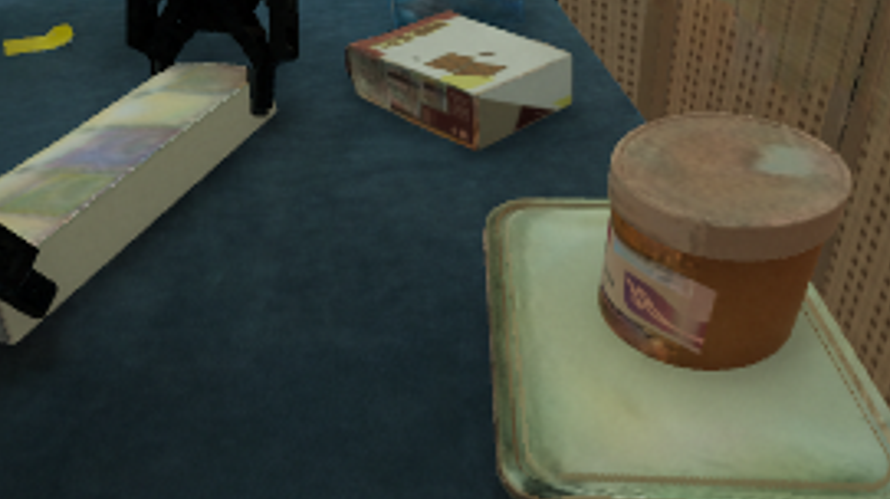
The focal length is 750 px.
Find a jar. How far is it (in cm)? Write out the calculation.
Pixel: (661, 313)
Edges: (601, 280), (797, 313)
Apparent size = sqrt((797 - 601)^2 + (313 - 280)^2) = 199 px
True size ≈ 8.1 cm
Distance = focal length * true size / apparent size = 750 * 8.1 / 199 = 30.5 cm
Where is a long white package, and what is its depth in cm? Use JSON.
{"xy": [123, 152], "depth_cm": 49.9}
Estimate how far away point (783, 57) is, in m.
0.910
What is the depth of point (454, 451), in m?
0.350
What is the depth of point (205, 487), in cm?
33.9
